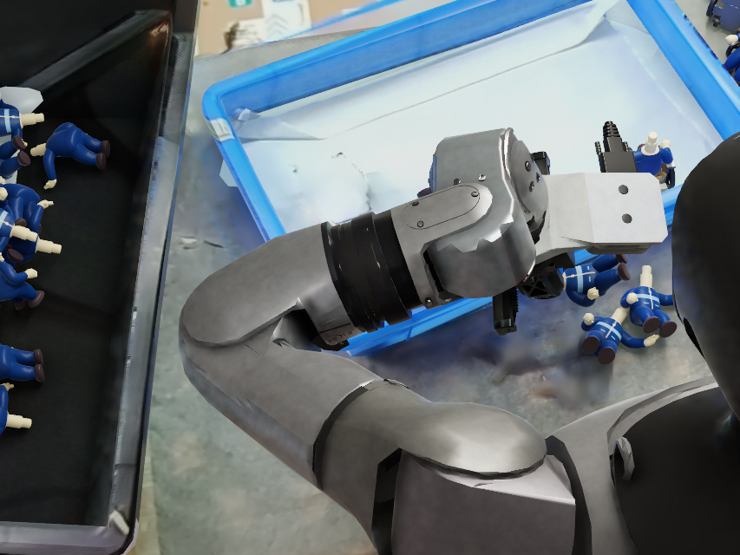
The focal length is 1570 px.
**Question:** What's the camera's distance to the surface at <379, 330>?
**Answer:** The image puts the surface at <379, 330> at a depth of 107.2cm.

**Question:** How far does the camera sit from the blue figurine at <642, 295>?
**Answer:** The image puts the blue figurine at <642, 295> at a depth of 112.5cm.

**Question:** What's the camera's distance to the surface at <473, 213>?
**Answer:** In this image, the depth of the surface at <473, 213> is roughly 84.2cm.

**Question:** Check which of the surface at <684, 471> and the surface at <149, 99> is farther from the camera.
**Answer:** Of the pair the surface at <684, 471> and the surface at <149, 99>, the one farther out is the surface at <149, 99>.

**Question:** i need the depth for the surface at <442, 510>
**Answer:** The surface at <442, 510> is at a depth of 72.4cm.

**Question:** How far into the scene is the surface at <1, 392>, counting from the camera?
**Answer:** Measured from the camera, the surface at <1, 392> is 109.0cm away.

**Question:** Depth estimate for the surface at <717, 434>, please.
**Answer:** The estimated depth of the surface at <717, 434> from the camera is 69.7cm.

**Question:** For the log: distance between the blue figurine at <642, 295> and the surface at <1, 392>?
**Answer:** Straight-line distance, the blue figurine at <642, 295> to the surface at <1, 392>: 45.6cm.

